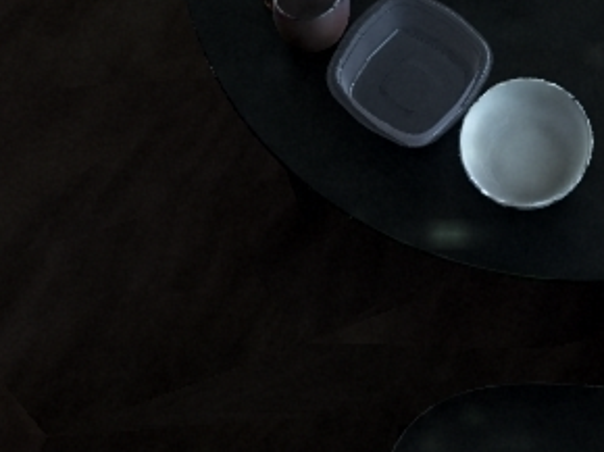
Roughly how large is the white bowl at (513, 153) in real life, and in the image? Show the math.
True size ≈ 15.6 cm
Opposite edges: (479, 189), (572, 96)
Apparent size = √((572 − 479)² + (189 − 96)²) = 132 px
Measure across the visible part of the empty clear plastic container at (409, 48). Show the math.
True size ≈ 18.3 cm
Opposite edges: (368, 128), (449, 8)
Apparent size = √((449 − 368)² + (128 − 8)²) = 145 px
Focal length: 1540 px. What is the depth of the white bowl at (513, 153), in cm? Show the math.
Distance = focal length × true size / apparent size = 1540 × 15.6 / 132 = 182.0 cm
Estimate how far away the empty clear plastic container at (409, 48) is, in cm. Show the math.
Distance = focal length × true size / apparent size = 1540 × 18.3 / 145 = 194.4 cm
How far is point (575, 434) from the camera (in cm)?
202.9
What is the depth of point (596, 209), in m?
1.85
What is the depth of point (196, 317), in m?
2.62
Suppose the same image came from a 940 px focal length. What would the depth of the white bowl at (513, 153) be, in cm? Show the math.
Distance = focal length × true size / apparent size = 940 × 15.6 / 132 = 111.1 cm
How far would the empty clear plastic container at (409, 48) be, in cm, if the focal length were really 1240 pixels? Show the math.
Distance = focal length × true size / apparent size = 1240 × 18.3 / 145 = 156.5 cm
